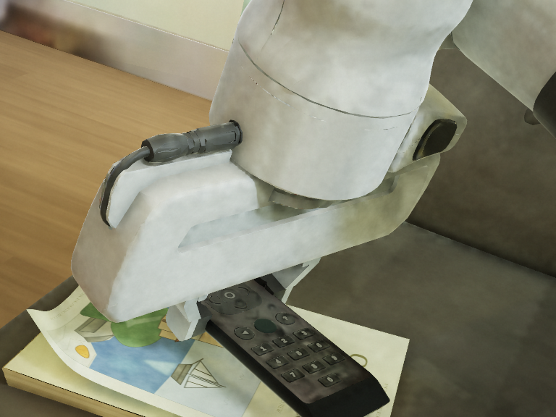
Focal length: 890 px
| the surface at (x=77, y=135) z distance from camera | 178.6 cm |
| the surface at (x=210, y=245) depth | 39.9 cm |
| sensor-to-surface at (x=274, y=355) distance | 44.9 cm |
| distance from camera to the surface at (x=165, y=211) | 36.2 cm |
| the surface at (x=47, y=179) z-depth | 160.6 cm |
| deeper of the surface at (x=369, y=58) and the surface at (x=373, y=278) | the surface at (x=373, y=278) |
